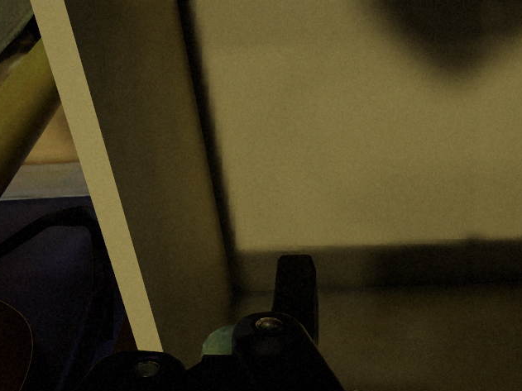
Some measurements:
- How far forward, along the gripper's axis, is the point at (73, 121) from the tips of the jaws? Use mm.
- 148 millimeters
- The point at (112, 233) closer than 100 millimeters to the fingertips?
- no
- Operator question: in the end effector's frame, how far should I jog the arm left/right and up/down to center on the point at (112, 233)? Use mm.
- left by 114 millimeters, down by 49 millimeters
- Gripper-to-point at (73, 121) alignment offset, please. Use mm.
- left by 121 millimeters, up by 4 millimeters
